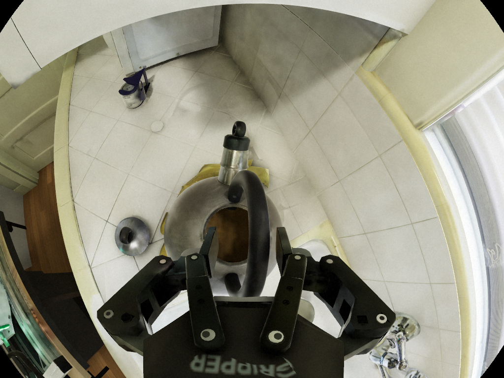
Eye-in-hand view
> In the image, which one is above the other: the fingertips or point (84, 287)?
The fingertips
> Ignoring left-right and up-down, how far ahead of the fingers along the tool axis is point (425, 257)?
2.5 centimeters
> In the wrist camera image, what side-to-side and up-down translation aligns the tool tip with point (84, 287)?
Left by 33.7 centimeters, then down by 19.3 centimeters
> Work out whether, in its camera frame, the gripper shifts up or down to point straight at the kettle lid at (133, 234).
Down
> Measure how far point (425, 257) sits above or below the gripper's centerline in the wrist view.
Down by 7.5 centimeters
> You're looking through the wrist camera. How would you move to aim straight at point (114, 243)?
Left by 26.7 centimeters, then down by 12.0 centimeters
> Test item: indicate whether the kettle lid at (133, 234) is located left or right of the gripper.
Left
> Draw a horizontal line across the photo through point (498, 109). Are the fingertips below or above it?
Below
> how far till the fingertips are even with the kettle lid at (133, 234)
13.6 centimeters
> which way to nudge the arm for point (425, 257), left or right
Right
